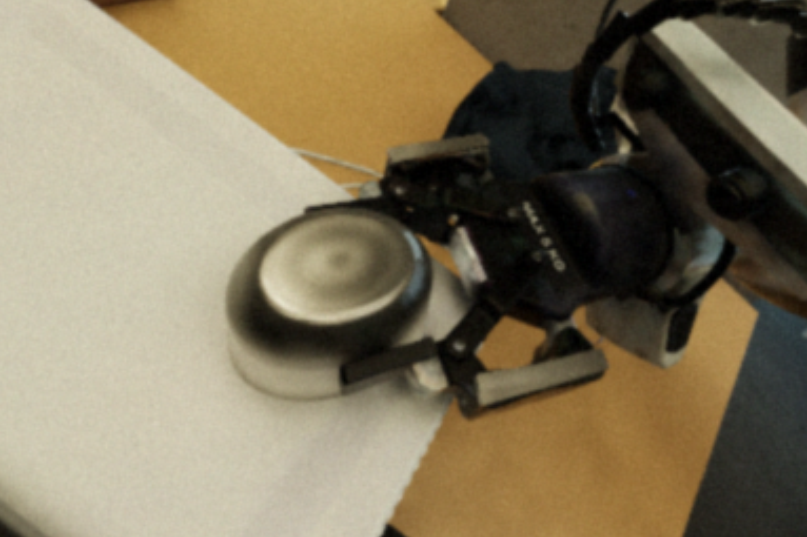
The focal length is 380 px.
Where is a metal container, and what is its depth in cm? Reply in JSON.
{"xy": [298, 350], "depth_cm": 12.6}
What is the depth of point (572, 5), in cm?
59.2
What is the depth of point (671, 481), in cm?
36.9
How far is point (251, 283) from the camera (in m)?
0.125
